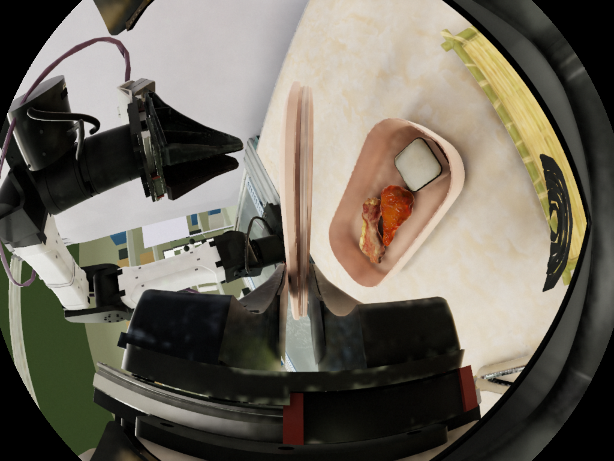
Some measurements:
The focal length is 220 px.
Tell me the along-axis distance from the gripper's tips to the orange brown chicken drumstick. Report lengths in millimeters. 81
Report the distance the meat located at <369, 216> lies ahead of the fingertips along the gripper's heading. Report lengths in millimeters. 101
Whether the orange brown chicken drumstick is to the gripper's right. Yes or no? Yes
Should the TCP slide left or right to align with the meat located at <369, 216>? right
